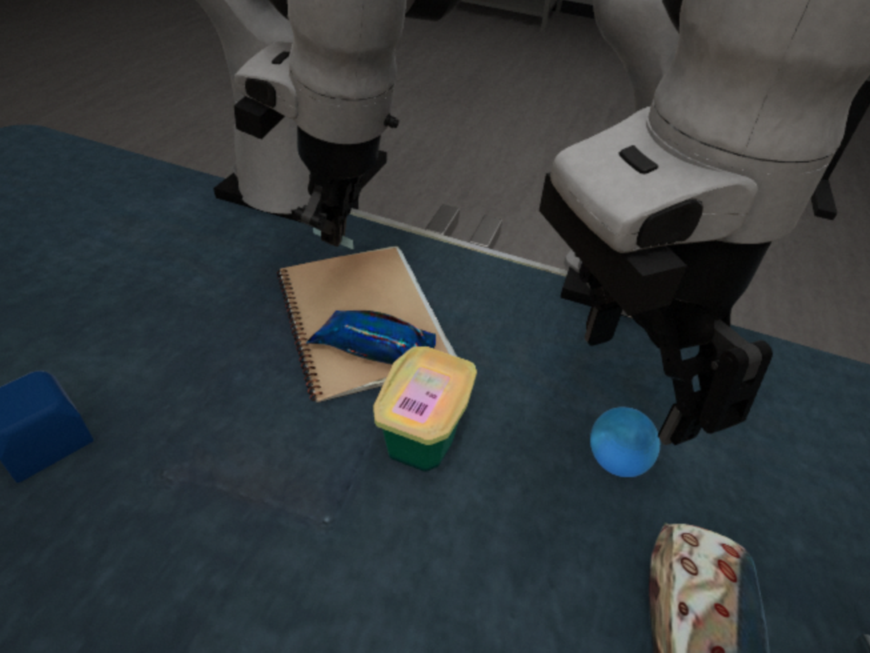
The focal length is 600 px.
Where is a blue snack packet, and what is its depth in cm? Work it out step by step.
Location: (375, 341)
Edges: (366, 359), (378, 311)
Size in the image = √((378 - 366)² + (359 - 311)²) = 49 px
True size ≈ 5.4 cm
Distance from the camera = focal length · true size / size in the image = 600 · 5.4 / 49 = 66.1 cm
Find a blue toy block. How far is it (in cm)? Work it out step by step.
Location: (39, 436)
Edges: (9, 382), (54, 463)
Size in the image = √((54 - 9)² + (463 - 382)²) = 93 px
True size ≈ 7.9 cm
Distance from the camera = focal length · true size / size in the image = 600 · 7.9 / 93 = 51.0 cm
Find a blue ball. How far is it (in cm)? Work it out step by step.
Location: (632, 441)
Edges: (624, 406), (624, 476)
Size in the image = 476 - 406 = 70 px
True size ≈ 6.1 cm
Distance from the camera = focal length · true size / size in the image = 600 · 6.1 / 70 = 52.3 cm
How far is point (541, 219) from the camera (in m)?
2.175
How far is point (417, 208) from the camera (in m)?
2.160
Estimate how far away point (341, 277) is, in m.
0.722
